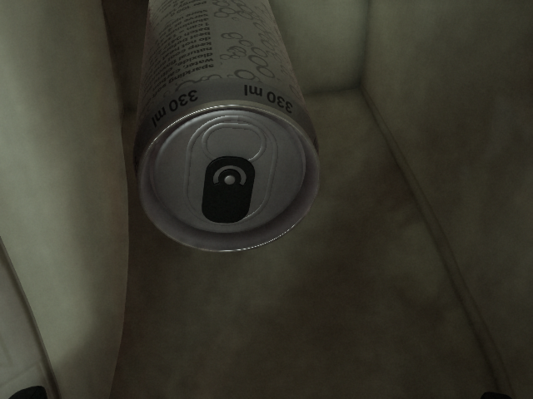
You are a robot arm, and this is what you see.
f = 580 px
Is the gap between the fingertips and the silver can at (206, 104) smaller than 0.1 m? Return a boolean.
true
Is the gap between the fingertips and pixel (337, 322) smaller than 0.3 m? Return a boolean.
true
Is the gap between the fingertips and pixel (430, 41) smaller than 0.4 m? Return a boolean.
true
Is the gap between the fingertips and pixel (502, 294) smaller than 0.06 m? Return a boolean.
false
